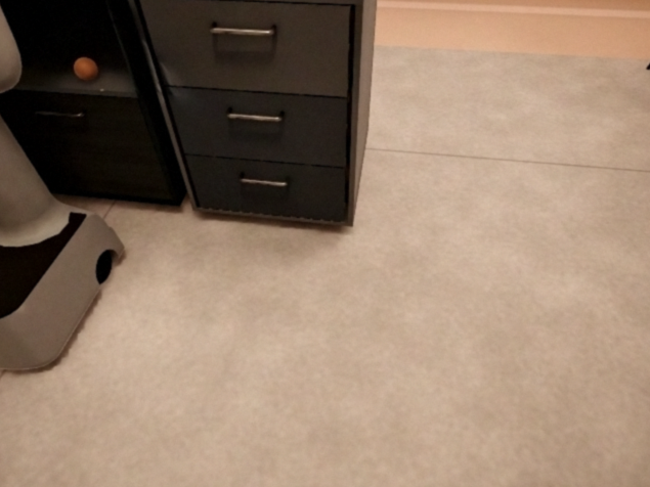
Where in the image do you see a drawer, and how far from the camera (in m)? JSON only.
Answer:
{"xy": [71, 139], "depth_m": 1.598}

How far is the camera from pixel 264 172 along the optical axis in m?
1.57

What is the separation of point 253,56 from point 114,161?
70.5cm

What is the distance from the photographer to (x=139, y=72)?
138.3 cm

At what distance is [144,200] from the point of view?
6.163 feet

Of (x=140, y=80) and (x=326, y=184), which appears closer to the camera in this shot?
(x=140, y=80)

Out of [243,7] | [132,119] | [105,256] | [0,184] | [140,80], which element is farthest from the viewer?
[105,256]

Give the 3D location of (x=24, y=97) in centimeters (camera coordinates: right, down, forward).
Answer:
(-97.5, -47.2, 149.2)

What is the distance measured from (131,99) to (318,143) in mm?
596

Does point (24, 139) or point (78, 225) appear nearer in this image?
point (78, 225)

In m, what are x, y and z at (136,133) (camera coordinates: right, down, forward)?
(-0.625, -0.365, 1.533)

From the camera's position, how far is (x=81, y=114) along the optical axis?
1.48 m

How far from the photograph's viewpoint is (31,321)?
127.3 cm

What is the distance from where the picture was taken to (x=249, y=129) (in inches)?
57.00

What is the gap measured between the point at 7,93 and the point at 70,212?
44.2 cm

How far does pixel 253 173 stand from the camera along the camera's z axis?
62.29 inches

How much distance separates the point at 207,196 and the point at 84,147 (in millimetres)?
449

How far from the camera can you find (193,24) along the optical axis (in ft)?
4.01
